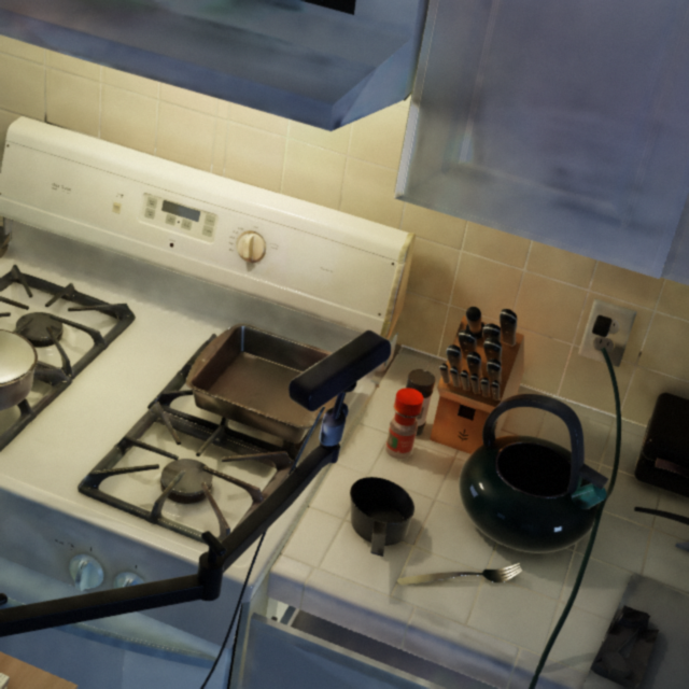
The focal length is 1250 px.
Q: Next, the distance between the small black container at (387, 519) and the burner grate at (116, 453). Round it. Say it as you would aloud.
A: forty-three centimetres
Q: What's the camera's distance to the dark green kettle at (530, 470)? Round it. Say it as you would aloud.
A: two hundred centimetres
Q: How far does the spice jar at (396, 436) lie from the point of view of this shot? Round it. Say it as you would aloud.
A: one hundred ninety-seven centimetres
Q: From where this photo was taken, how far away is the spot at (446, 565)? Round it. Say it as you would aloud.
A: one hundred eighty-two centimetres
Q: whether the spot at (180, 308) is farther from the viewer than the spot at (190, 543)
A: yes
